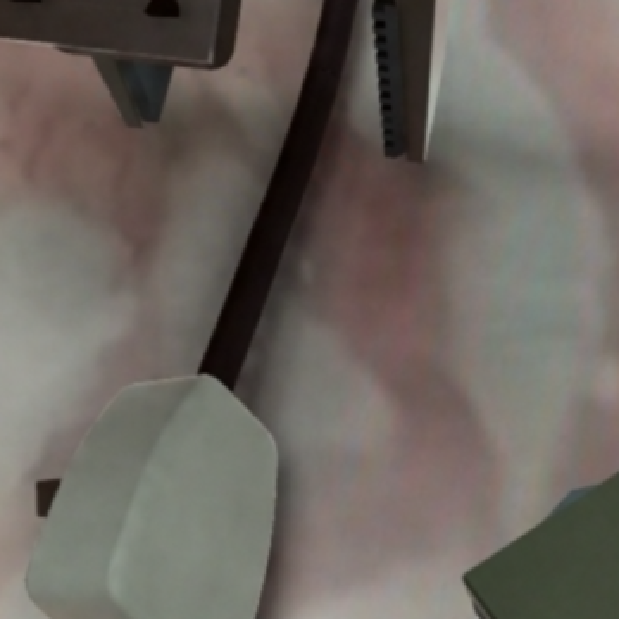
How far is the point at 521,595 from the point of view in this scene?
4.49 inches

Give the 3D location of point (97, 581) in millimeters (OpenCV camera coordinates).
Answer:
(-31, 40, 193)

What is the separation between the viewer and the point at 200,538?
0.21 metres

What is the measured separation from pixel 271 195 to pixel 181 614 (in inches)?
3.35

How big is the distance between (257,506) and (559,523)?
11.3 cm

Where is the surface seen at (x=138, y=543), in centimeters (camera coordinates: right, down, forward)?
(-2.6, 3.5, 19.7)

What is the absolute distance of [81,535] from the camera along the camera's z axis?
20.0cm

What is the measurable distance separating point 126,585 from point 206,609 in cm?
2.0

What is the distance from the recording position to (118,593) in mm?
193

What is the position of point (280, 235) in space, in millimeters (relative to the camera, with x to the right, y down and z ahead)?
(-6, -14, 248)

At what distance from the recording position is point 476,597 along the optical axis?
115 millimetres

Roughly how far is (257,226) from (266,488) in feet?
0.17

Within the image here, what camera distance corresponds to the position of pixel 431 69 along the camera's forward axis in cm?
21.7

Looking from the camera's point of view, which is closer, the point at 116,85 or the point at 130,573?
the point at 130,573

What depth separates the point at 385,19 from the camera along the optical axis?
204 mm

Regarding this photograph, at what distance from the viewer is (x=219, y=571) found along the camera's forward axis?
0.21 meters

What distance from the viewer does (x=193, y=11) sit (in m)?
0.14

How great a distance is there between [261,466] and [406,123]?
65 millimetres

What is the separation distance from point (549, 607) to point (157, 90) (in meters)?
0.16
